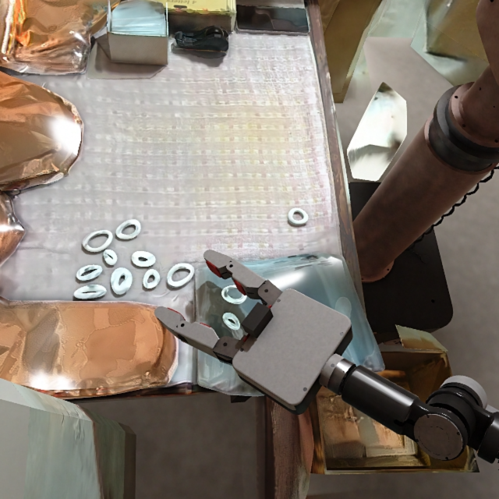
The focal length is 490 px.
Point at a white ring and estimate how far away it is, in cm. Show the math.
Position in the image: (151, 256)
Opposite edges: (131, 258), (155, 258)
Apparent size = 155 - 131 = 24 px
Real size ≈ 4.0 cm
Distance = focal length · real size / apparent size = 490 · 4.0 / 24 = 81.7 cm
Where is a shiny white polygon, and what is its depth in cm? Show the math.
Position in the image: (385, 141)
Opposite edges: (358, 178), (399, 95)
Apparent size = √((399 - 358)² + (178 - 95)²) = 93 px
Real size ≈ 32.9 cm
Distance = focal length · real size / apparent size = 490 · 32.9 / 93 = 173.3 cm
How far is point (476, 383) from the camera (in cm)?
64.6
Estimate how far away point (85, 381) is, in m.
0.760
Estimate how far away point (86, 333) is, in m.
0.794
